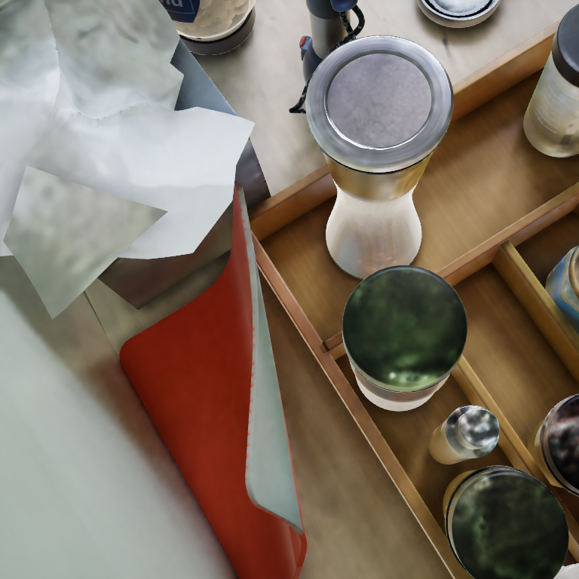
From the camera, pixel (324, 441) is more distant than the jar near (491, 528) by 0.152 m.
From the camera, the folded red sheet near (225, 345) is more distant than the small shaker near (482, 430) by 0.169 m.
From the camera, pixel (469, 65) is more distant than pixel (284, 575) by 0.089 m.
